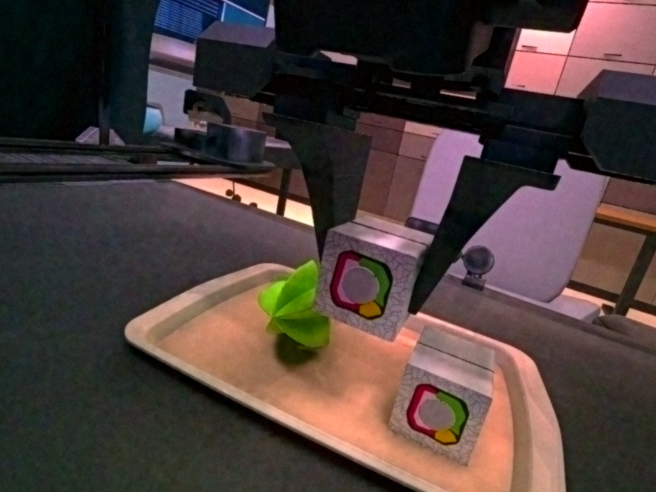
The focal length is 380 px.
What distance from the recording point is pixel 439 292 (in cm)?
36.7

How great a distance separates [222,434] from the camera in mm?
164

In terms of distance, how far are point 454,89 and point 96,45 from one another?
0.696 m

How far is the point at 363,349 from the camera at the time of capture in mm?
240

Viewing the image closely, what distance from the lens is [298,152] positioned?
15.4 cm

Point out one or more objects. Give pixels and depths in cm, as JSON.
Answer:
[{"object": "white block", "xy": [374, 298], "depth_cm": 14.9}]

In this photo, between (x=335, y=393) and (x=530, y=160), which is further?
(x=335, y=393)

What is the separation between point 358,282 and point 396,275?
0.016 meters

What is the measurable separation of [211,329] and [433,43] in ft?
0.670

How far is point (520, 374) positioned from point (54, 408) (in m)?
0.241

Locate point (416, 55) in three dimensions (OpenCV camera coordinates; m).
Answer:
(0.018, -0.039, 0.074)

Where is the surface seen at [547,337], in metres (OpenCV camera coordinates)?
(0.188, 0.078, 0.315)

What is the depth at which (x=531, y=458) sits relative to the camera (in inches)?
6.50

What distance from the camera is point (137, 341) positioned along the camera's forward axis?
193mm

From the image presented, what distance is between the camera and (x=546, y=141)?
12.2 cm

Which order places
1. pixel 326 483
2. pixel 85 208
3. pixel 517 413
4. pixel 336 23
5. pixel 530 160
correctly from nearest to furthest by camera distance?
pixel 336 23 → pixel 530 160 → pixel 326 483 → pixel 517 413 → pixel 85 208

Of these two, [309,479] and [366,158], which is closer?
[309,479]

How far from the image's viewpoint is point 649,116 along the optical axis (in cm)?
9.4
